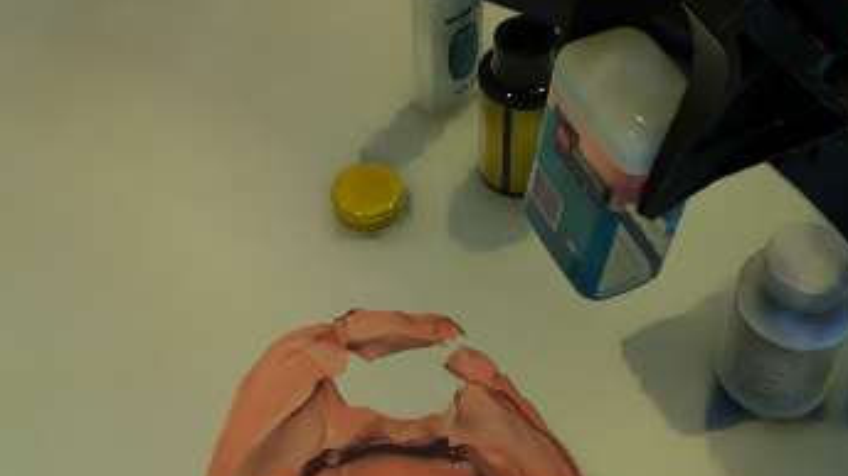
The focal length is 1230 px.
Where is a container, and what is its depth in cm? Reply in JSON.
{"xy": [615, 104], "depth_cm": 42.8}
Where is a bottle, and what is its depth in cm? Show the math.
Pixel: (772, 373)
Opposite edges: (727, 321), (840, 357)
Size in pixels = sqrt((840 - 727)**2 + (357 - 321)**2) = 119 px
Real size ~ 5.3 cm
Depth = focal length * real size / size in pixels = 1230 * 5.3 / 119 = 54.8 cm
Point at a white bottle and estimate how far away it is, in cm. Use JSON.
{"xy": [442, 45], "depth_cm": 70.2}
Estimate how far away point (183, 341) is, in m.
0.643
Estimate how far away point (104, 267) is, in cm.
67.6
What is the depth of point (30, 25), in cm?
80.8
